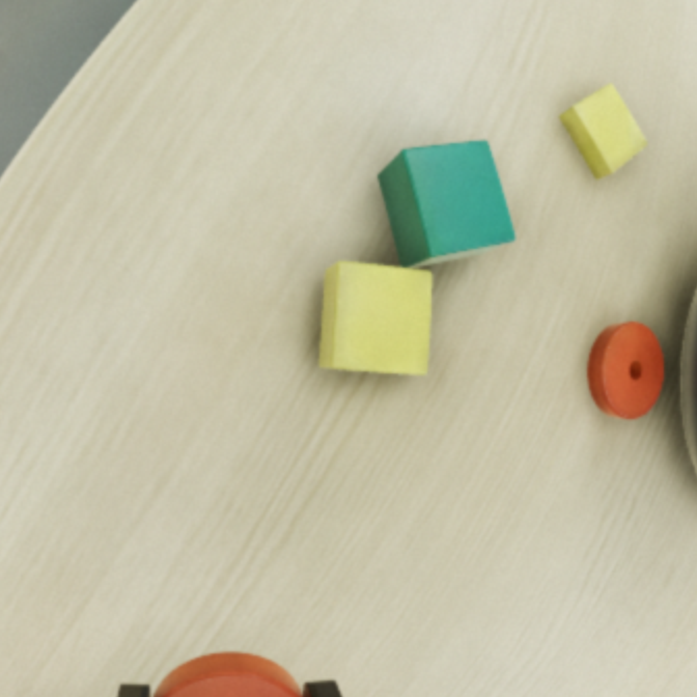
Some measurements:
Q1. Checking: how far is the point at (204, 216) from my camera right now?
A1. 166mm

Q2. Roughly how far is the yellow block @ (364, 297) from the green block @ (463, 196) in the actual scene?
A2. 44mm

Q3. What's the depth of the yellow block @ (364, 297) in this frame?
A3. 162mm

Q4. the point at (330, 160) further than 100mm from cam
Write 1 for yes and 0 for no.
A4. 1

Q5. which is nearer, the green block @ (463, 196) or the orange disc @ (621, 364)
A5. The green block

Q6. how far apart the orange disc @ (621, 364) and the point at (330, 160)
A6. 131mm

